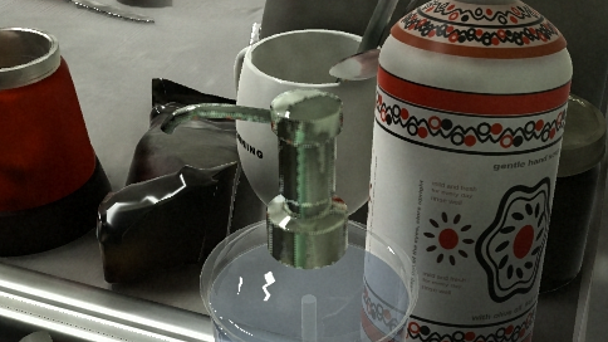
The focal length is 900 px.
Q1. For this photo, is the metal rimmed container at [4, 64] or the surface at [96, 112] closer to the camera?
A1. the metal rimmed container at [4, 64]

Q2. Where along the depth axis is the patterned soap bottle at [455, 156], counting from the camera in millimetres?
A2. 405 millimeters

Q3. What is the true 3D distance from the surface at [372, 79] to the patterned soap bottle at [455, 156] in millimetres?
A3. 137 millimeters

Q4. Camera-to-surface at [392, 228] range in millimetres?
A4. 437 millimeters

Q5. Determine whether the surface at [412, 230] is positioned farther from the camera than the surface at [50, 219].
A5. no

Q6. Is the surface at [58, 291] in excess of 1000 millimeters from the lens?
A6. no

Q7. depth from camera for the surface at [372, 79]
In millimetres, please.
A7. 531 millimeters

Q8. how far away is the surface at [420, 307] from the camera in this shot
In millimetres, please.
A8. 440 millimeters

